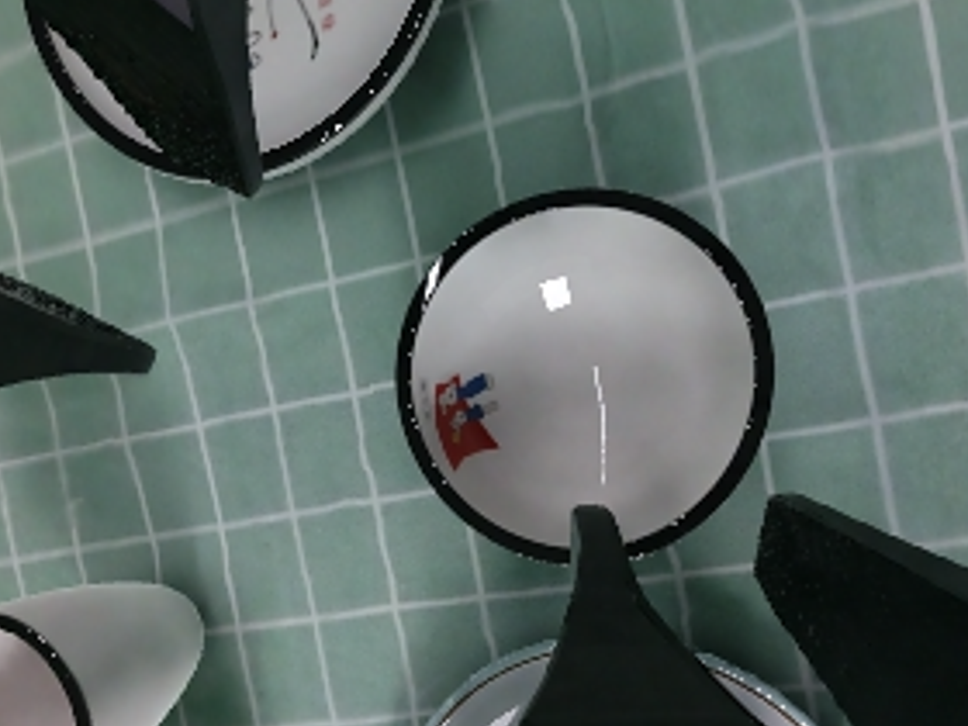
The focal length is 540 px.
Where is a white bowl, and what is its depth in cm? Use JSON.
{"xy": [547, 292], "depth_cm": 19.5}
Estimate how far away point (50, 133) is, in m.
0.252
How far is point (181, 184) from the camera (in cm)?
24.0
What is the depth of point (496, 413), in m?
0.203
